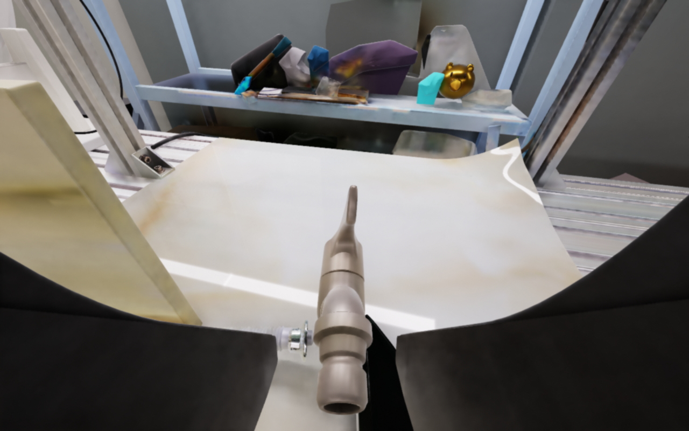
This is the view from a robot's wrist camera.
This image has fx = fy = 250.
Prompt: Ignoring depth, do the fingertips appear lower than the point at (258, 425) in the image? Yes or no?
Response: No.

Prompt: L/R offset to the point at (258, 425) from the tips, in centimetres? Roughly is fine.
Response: Left by 5 centimetres.

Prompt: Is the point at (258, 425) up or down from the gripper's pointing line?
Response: Down.

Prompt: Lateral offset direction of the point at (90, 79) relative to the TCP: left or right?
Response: Left.

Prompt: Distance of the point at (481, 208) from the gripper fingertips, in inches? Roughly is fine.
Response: 11 inches.

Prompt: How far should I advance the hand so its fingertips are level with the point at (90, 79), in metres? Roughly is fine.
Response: 0.23 metres.

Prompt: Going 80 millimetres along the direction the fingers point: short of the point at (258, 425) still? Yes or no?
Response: No.

